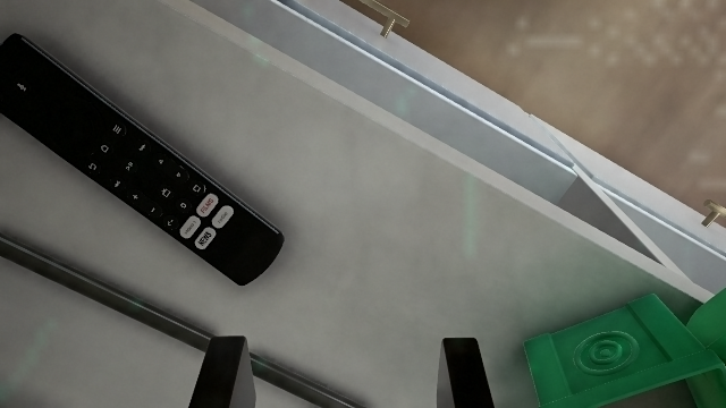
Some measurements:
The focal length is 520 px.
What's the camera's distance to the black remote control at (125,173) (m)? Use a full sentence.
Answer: The range from the camera to the black remote control at (125,173) is 0.249 metres.
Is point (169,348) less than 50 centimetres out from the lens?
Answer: Yep.
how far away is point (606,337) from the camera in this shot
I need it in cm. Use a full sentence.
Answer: The depth of point (606,337) is 25.8 centimetres.
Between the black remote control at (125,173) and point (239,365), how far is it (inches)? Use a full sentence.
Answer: A string stretched from point (239,365) to the black remote control at (125,173) would measure 7.0 inches.
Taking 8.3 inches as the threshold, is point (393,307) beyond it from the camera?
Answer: Yep.
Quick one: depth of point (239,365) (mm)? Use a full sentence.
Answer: Measured from the camera, point (239,365) is 102 millimetres away.
